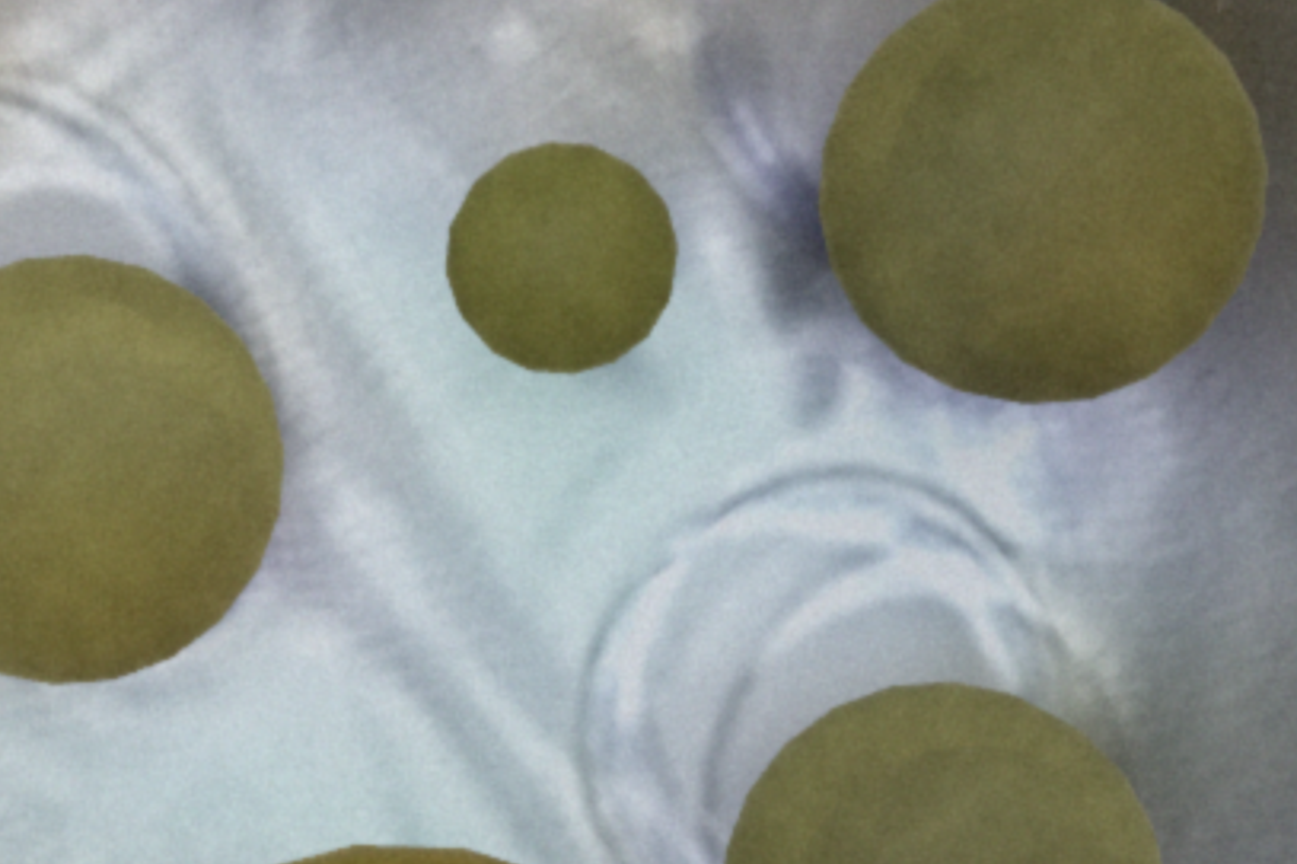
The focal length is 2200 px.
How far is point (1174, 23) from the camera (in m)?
0.173
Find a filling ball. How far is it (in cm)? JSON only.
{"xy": [600, 263], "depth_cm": 18.0}
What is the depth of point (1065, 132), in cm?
16.6
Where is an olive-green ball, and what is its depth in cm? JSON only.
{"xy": [141, 444], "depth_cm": 17.4}
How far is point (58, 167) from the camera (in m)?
0.202
